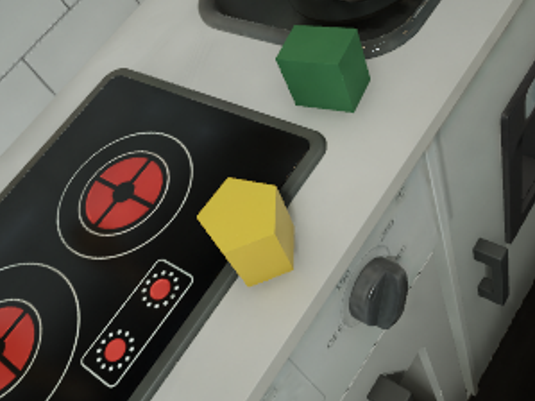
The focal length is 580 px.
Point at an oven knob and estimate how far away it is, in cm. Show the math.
Location: (382, 276)
Endpoints: (369, 325), (391, 259)
Size in pixels = √((391 - 369)² + (325 - 259)²) = 70 px
True size ≈ 4.0 cm
Depth = focal length × true size / size in pixels = 580 × 4.0 / 70 = 33.1 cm
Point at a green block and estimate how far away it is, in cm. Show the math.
Location: (335, 58)
Endpoints: (277, 66), (368, 71)
Size in pixels = √((368 - 277)² + (71 - 66)²) = 91 px
True size ≈ 5.2 cm
Depth = focal length × true size / size in pixels = 580 × 5.2 / 91 = 33.1 cm
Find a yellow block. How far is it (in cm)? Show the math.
Location: (267, 224)
Endpoints: (223, 184), (287, 272)
Size in pixels = √((287 - 223)² + (272 - 184)²) = 109 px
True size ≈ 5.3 cm
Depth = focal length × true size / size in pixels = 580 × 5.3 / 109 = 28.2 cm
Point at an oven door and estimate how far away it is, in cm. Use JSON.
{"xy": [419, 396], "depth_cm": 57.5}
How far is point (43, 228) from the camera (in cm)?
35.5
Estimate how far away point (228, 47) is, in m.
0.40
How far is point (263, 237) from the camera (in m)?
0.26
